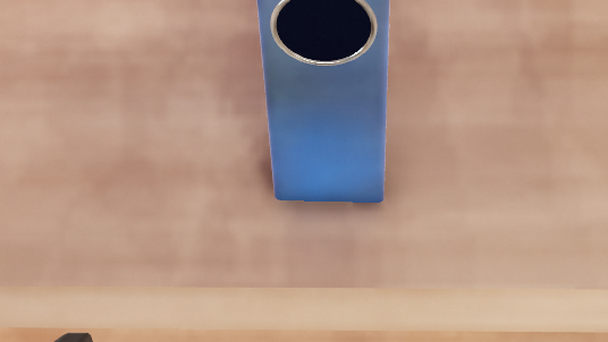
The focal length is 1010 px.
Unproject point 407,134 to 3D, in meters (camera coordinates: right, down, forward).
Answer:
(0.037, -0.013, 0.355)

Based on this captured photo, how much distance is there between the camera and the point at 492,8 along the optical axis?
399 mm

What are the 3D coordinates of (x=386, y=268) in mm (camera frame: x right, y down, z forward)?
(26, 30, 317)

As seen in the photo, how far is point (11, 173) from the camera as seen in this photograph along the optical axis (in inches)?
13.74

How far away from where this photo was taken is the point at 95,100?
0.372 m

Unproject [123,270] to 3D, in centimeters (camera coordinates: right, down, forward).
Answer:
(-5.7, 3.1, 32.0)

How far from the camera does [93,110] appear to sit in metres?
0.368

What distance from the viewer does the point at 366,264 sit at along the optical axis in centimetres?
31.9

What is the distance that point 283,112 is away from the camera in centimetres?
30.4

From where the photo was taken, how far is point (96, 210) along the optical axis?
1.106 feet

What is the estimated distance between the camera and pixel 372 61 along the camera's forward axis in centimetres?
28.6

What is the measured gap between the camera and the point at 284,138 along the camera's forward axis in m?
0.313
